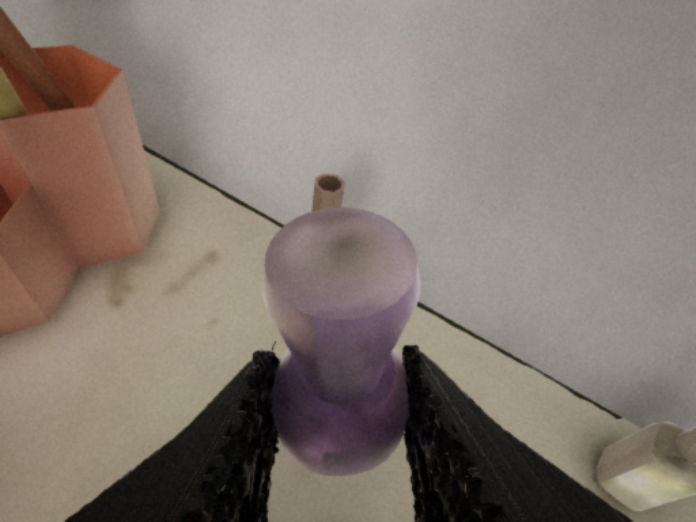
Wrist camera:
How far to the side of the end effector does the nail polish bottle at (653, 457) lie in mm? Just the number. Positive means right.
115
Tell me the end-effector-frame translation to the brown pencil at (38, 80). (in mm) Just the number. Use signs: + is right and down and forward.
-126, -48, 123
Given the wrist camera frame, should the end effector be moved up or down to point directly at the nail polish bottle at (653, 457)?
down
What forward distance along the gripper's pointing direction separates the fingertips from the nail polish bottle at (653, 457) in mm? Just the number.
22
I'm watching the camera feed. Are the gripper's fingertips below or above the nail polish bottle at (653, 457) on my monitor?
above
